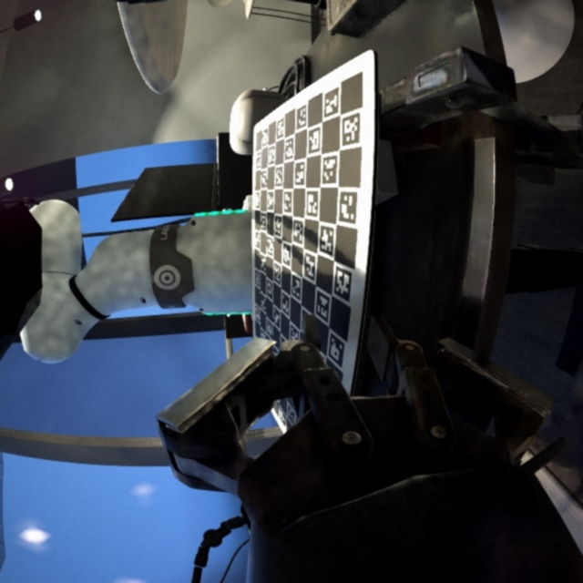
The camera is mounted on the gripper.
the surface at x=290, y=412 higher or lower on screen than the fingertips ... lower
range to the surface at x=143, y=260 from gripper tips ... 281mm
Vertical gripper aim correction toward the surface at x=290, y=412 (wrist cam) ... down
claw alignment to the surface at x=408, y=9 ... 48mm right; 212mm up
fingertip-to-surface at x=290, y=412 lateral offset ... 31mm left
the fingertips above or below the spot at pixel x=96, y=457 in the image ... above
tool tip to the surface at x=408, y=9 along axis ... 20mm
